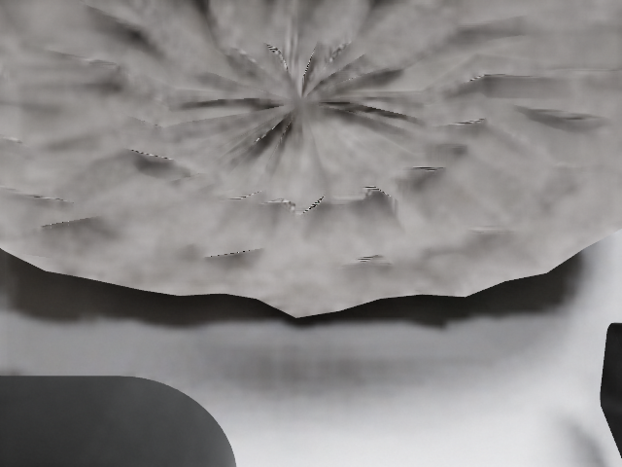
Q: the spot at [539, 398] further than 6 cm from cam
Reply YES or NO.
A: YES.
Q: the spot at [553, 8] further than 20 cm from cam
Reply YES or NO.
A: NO.
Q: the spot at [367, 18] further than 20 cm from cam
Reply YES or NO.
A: NO.
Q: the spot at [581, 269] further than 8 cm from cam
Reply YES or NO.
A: YES.
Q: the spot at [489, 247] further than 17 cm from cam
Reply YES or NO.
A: NO.
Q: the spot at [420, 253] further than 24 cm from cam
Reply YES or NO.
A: NO.
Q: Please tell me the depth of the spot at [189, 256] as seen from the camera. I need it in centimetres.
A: Roughly 12.4 cm.
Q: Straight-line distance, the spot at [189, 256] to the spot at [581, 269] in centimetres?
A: My estimate is 8.0 cm.
